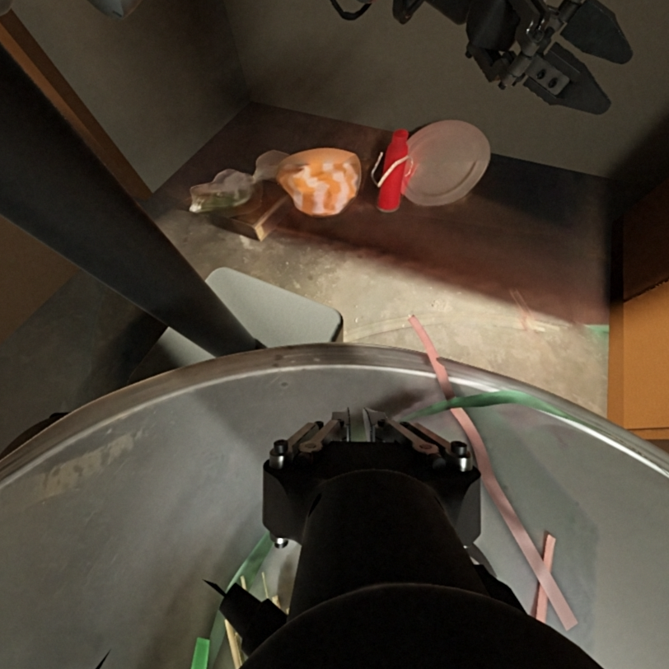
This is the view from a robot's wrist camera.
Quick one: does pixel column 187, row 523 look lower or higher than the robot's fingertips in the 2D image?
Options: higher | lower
lower
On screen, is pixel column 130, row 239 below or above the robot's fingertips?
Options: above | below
above
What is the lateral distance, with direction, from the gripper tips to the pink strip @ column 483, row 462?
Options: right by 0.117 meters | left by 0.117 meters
right by 0.117 meters
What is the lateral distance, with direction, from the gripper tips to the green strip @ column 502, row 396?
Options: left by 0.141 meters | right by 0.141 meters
right by 0.141 meters
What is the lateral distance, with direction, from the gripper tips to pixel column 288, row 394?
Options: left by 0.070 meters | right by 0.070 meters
left by 0.070 meters
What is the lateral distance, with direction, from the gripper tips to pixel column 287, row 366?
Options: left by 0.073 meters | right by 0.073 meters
left by 0.073 meters
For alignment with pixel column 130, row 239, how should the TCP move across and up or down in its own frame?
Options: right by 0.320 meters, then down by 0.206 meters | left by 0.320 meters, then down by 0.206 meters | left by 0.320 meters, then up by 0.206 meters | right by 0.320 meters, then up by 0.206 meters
left by 0.320 meters, then up by 0.206 meters
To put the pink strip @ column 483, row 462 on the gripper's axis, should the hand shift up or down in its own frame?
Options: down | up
down
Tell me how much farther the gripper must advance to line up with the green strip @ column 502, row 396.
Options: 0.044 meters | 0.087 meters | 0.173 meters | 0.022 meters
0.022 meters
